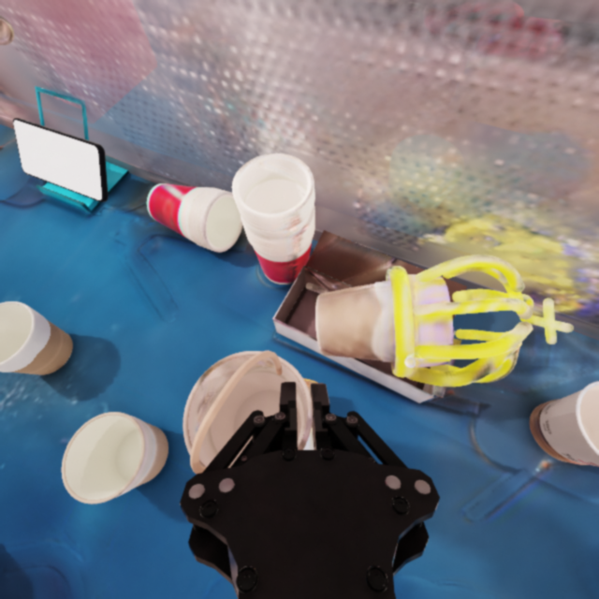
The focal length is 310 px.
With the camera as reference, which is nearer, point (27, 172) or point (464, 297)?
point (464, 297)

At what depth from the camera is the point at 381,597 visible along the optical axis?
0.083 metres

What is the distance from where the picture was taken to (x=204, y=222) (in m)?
0.349

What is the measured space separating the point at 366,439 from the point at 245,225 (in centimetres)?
22.0

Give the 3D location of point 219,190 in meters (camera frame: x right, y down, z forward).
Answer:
(-0.094, -0.128, 0.366)

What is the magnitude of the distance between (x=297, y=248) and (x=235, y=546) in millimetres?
245

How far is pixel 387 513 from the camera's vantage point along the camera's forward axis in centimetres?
10.4

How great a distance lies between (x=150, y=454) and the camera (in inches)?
10.35

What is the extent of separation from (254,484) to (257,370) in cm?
8.3

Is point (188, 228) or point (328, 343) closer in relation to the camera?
point (328, 343)

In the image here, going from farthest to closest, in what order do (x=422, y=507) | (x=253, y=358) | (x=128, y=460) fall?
(x=128, y=460)
(x=253, y=358)
(x=422, y=507)

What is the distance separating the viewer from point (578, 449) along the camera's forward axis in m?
0.248

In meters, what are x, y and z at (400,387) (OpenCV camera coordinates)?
(0.099, 0.087, 0.306)

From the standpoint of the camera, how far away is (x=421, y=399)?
11.91 inches

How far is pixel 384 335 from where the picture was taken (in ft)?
0.802

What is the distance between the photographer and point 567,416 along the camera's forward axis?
254 millimetres

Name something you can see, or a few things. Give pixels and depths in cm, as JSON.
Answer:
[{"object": "smartphone", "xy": [55, 164], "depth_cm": 43.1}, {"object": "cup", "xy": [388, 329], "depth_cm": 24.3}]

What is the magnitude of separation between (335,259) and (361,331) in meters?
0.115
